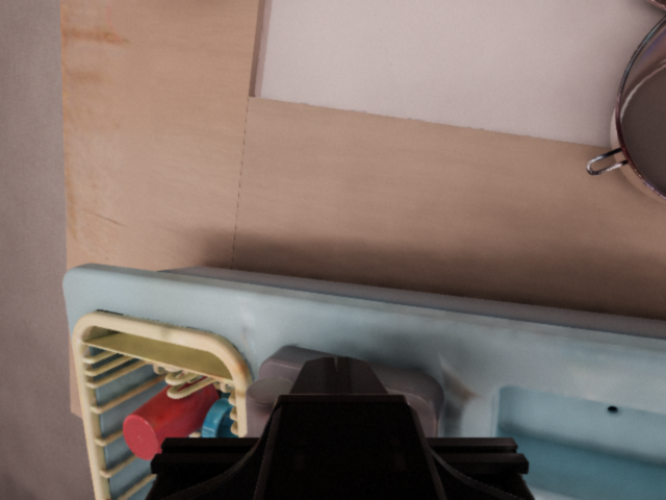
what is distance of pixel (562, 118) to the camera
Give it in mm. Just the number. 224
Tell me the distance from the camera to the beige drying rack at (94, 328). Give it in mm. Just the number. 257
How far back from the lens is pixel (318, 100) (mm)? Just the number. 283
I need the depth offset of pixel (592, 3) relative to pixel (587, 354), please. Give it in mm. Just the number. 73
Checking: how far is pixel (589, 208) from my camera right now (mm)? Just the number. 220
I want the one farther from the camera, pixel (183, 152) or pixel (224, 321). pixel (183, 152)
